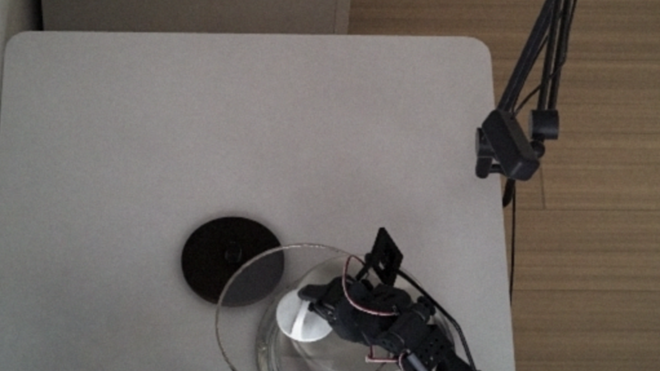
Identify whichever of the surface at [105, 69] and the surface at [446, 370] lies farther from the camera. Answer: the surface at [105, 69]
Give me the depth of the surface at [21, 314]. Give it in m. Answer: 2.72 m
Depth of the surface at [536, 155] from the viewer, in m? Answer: 2.29 m
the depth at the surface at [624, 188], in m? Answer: 3.76 m
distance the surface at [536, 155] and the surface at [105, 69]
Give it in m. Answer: 0.81 m
